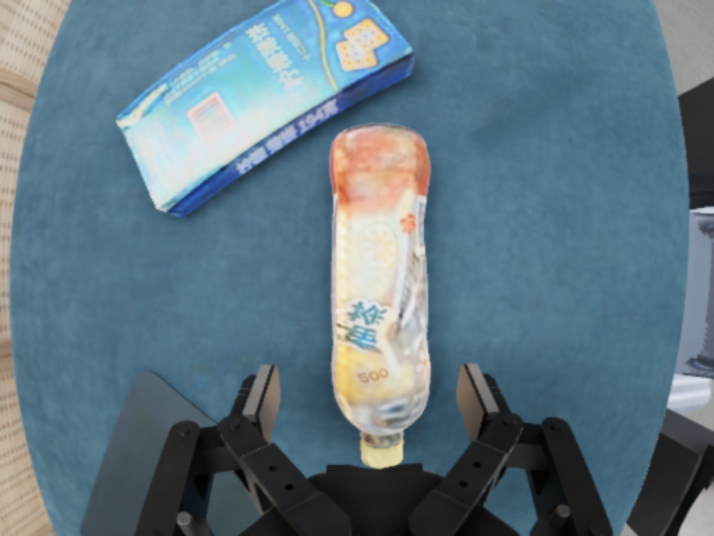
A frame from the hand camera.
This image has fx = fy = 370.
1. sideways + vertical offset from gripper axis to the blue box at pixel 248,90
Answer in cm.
Left 8.2 cm, up 14.5 cm
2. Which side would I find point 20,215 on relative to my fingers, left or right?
Left
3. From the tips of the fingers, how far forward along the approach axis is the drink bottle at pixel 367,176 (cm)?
Approximately 6.5 cm
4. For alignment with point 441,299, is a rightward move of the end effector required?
Yep
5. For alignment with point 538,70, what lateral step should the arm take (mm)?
Right 150 mm
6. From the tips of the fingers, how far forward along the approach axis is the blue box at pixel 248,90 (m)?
Approximately 0.116 m
